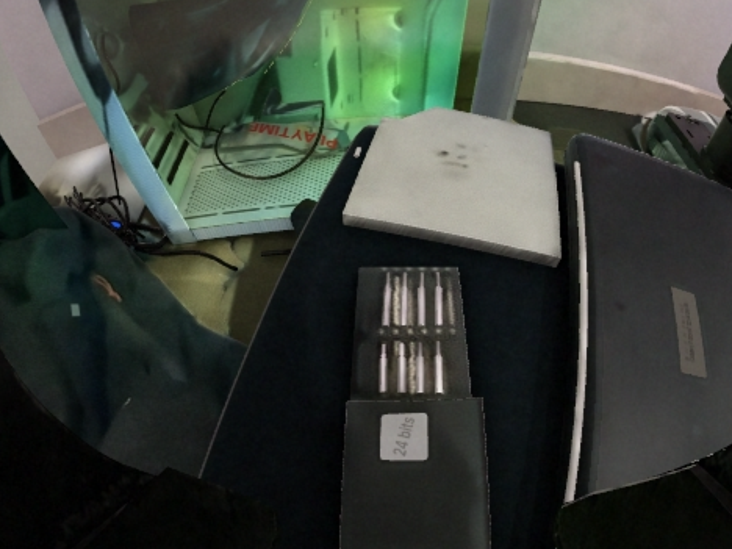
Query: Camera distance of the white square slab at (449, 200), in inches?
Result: 8.4
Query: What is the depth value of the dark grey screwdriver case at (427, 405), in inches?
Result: 5.7
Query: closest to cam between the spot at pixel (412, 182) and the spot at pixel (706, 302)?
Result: spot at pixel (706, 302)
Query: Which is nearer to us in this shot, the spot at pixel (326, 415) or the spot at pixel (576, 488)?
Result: spot at pixel (576, 488)
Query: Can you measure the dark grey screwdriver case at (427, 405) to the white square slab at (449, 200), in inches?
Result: 4.7
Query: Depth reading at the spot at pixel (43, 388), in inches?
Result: 9.7
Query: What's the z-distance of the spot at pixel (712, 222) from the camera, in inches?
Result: 7.0
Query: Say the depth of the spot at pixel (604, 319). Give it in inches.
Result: 5.8
